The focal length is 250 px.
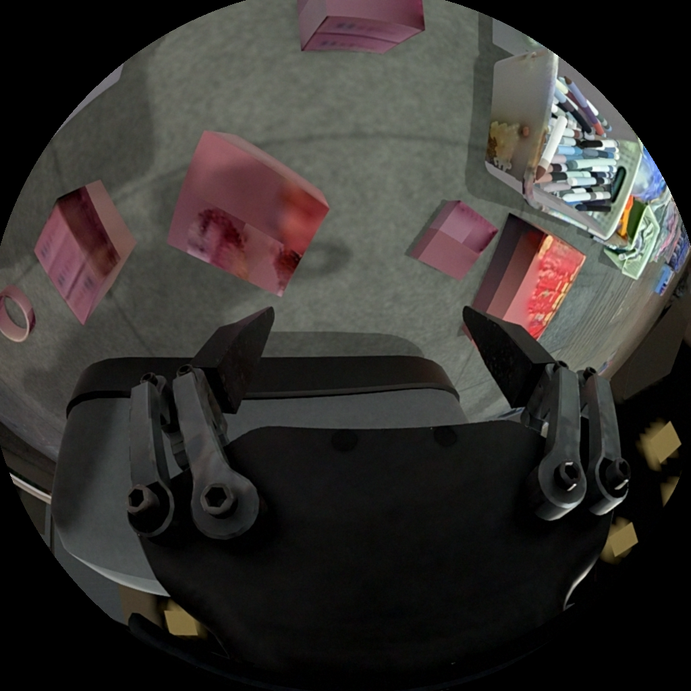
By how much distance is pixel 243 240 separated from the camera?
0.141m

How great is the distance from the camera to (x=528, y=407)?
65 millimetres

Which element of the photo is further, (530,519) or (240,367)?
(240,367)

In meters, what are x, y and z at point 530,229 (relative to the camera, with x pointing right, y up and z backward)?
(0.212, 0.134, -0.207)

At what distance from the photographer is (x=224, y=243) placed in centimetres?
13.8

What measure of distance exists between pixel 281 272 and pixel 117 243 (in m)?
0.151

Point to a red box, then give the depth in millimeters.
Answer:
[532,268], 225 millimeters

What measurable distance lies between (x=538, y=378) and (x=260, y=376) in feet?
0.655

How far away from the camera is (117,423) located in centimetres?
13.3

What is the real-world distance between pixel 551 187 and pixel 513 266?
4.40 inches

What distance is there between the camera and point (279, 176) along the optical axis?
0.119 metres

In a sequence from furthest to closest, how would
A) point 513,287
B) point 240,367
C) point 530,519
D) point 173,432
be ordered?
point 513,287, point 240,367, point 173,432, point 530,519

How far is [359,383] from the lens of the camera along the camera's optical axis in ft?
0.758

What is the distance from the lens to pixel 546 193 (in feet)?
0.680

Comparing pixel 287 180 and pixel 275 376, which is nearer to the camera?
pixel 287 180

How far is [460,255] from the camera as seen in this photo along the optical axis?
22.9cm

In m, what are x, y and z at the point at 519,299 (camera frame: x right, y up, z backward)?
(0.223, 0.059, -0.259)

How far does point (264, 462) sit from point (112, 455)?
0.190 m

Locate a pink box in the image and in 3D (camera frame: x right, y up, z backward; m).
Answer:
(443, 244), at (0.097, 0.100, -0.220)
